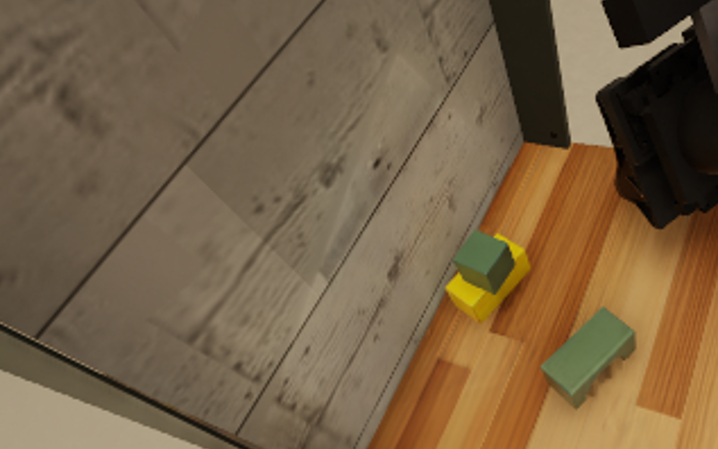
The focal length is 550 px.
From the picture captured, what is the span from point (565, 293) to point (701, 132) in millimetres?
162

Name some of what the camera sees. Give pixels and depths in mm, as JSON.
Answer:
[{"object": "yellow block", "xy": [476, 302], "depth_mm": 381}, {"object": "green arch", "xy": [569, 361], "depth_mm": 320}]

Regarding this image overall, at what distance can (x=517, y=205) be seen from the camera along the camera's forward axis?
45.2 centimetres

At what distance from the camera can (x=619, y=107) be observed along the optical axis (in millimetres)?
296

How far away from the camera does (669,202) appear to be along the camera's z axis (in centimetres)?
31.7

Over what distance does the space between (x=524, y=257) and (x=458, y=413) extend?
0.124 m

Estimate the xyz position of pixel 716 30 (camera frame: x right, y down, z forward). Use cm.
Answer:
(18.2, -10.1, 24.4)

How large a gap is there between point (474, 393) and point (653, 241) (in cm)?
18.0

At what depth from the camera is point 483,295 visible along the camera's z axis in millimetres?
382

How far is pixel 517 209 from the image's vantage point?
1.473ft

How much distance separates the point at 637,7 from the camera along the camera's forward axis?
0.236m

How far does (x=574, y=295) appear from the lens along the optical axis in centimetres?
37.8

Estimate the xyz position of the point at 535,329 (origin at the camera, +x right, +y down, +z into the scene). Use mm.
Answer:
(133, 77, 376)

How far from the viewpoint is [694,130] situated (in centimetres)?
26.9
